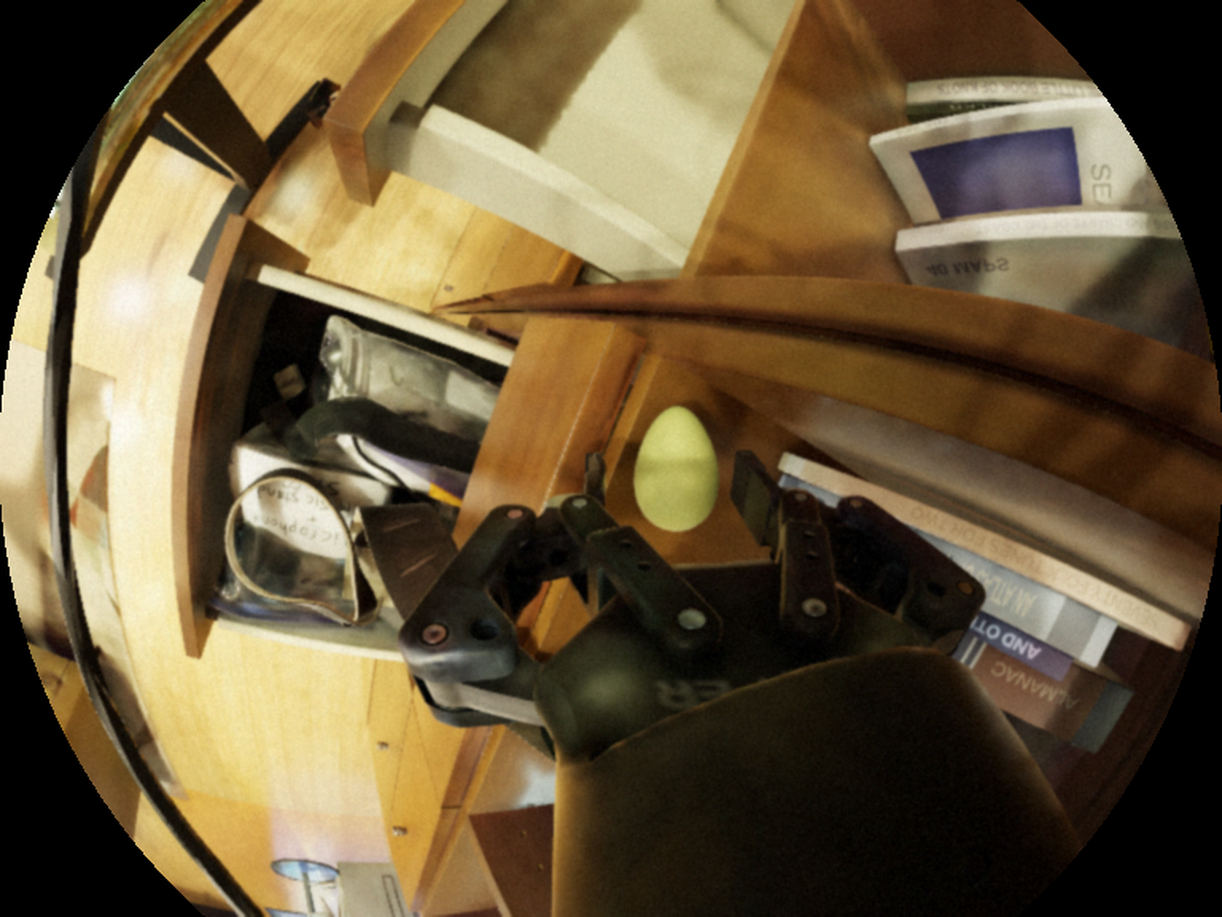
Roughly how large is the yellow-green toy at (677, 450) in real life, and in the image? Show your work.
True span ~ 5.1 cm
Edges: (677, 406), (677, 531)
Span in the image = 531 - 406 = 125 px
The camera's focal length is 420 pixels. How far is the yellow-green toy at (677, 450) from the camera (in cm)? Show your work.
Depth = focal length * true span / span in the image = 420 * 5.1 / 125 = 17.1 cm
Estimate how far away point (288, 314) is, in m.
0.282
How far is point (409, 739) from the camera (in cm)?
31.3
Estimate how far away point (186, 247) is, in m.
0.618
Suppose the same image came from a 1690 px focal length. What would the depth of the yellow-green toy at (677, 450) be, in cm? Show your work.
Depth = focal length * true span / span in the image = 1690 * 5.1 / 125 = 69.0 cm
